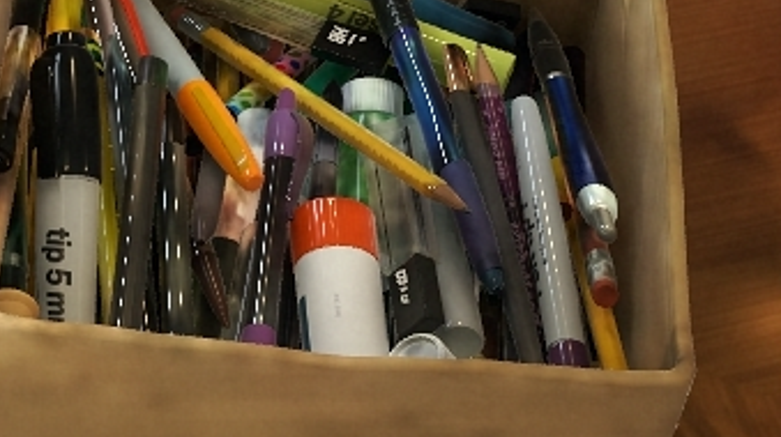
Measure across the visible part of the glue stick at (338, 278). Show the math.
True size ≈ 2.5 cm
Opposite edges: (295, 283), (379, 274)
Size in pixels = √((379 - 295)² + (283 - 274)²) = 84 px
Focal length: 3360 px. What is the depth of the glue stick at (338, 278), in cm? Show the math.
Depth = focal length · true size / size in pixels = 3360 · 2.5 / 84 = 100.0 cm
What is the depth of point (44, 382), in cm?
90.1
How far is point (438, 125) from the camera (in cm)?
101.5
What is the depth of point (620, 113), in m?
1.04
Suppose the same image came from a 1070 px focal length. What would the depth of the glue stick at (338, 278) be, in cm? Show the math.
Depth = focal length · true size / size in pixels = 1070 · 2.5 / 84 = 31.8 cm
